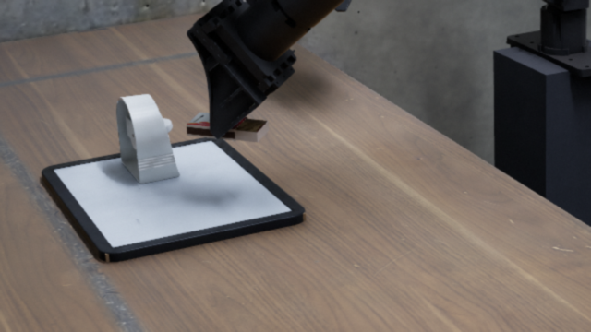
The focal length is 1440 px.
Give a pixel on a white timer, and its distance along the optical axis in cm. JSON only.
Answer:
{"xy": [136, 126], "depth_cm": 153.8}

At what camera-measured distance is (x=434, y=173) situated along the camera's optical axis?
1.566 m

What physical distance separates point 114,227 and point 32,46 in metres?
0.790

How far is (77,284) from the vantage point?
134.5 cm

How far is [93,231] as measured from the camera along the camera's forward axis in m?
1.436

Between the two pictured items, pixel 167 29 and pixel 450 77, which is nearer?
pixel 167 29

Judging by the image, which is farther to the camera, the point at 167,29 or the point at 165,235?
the point at 167,29

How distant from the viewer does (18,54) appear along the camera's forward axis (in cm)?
212.8

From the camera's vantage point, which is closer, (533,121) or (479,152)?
(533,121)

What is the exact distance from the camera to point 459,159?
1.605 m

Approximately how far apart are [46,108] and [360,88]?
0.409m

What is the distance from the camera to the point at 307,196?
1523 mm

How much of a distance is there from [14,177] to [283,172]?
30.7 cm

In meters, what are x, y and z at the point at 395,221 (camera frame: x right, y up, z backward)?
(0.101, -0.056, -1.445)

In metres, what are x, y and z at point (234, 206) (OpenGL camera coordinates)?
(-0.063, -0.041, -1.483)

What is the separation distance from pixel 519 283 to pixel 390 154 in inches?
14.60

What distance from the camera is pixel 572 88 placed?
6.280ft

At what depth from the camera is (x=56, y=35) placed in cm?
222.2

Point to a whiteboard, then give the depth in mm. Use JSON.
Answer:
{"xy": [213, 210], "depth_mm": 1474}
